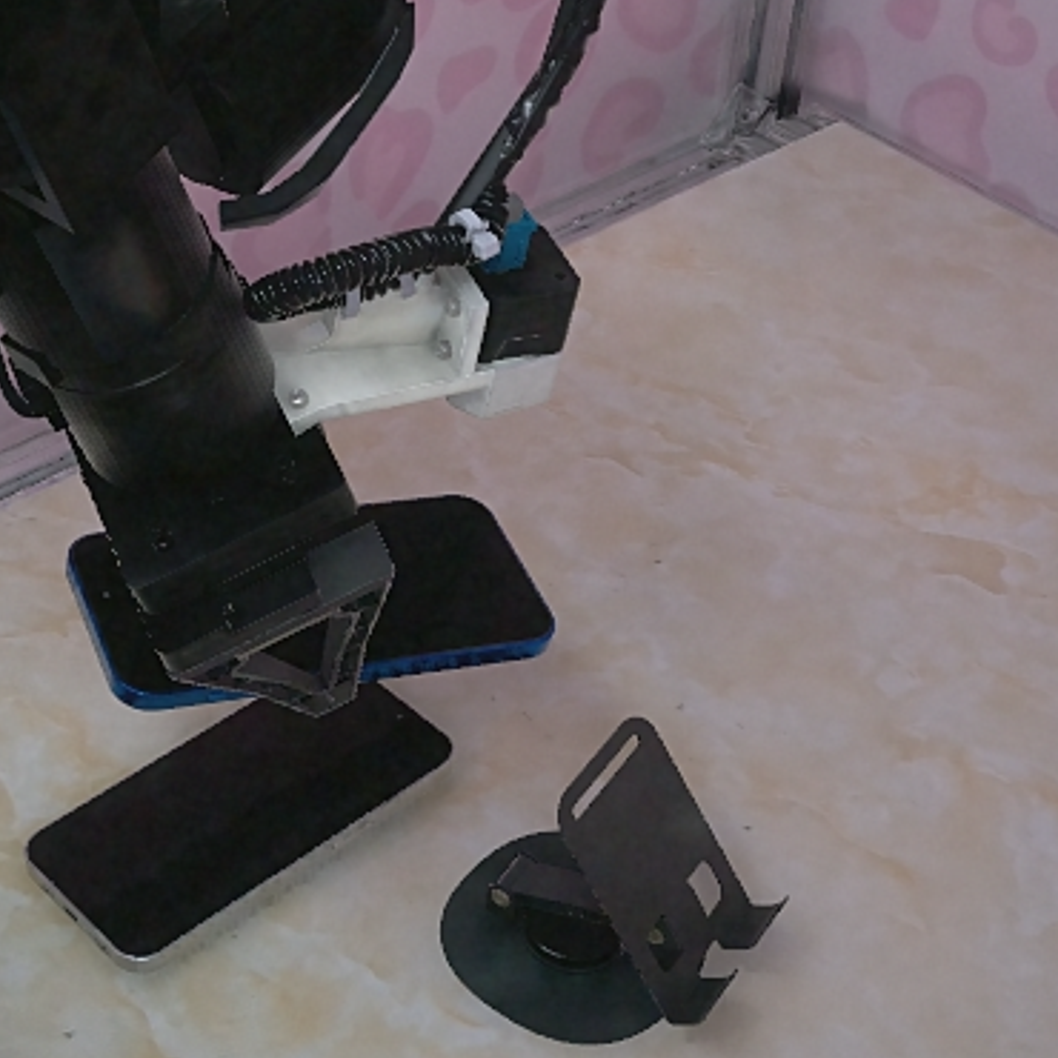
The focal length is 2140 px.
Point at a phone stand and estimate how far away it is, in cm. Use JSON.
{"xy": [579, 925], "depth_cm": 70.4}
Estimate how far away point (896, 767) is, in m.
0.769
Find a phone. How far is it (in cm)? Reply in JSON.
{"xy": [290, 793], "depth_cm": 74.4}
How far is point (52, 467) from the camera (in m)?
0.932
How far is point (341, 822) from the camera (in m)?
0.733
